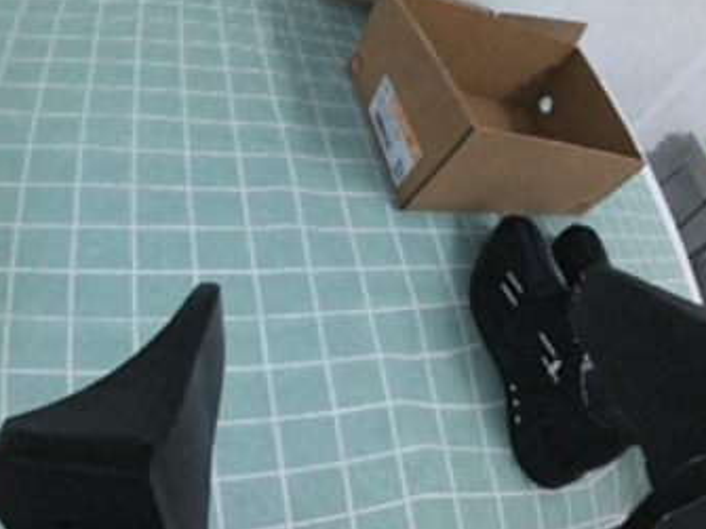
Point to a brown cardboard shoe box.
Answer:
(422, 87)

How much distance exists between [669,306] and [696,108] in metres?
1.510

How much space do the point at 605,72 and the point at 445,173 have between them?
838 mm

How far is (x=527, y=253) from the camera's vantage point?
43.7 centimetres

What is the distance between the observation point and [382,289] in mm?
419

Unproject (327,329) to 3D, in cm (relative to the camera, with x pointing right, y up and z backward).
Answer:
(-1.9, -5.2, -37.8)

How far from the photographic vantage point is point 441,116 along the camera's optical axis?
39.7 cm

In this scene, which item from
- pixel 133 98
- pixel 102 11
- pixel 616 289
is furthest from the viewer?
pixel 102 11

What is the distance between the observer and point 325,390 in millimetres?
354

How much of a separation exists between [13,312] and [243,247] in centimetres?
18.8

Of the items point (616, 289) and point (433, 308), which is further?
point (433, 308)

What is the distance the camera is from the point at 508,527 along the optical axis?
0.366 m

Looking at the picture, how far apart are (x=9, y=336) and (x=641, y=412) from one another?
0.348 m

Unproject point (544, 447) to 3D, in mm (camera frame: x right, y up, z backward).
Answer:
(172, -158, -376)

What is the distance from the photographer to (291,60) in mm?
517

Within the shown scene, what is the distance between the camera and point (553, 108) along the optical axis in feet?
2.091

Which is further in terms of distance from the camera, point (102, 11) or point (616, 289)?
point (102, 11)

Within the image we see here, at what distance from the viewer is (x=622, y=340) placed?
11.4cm
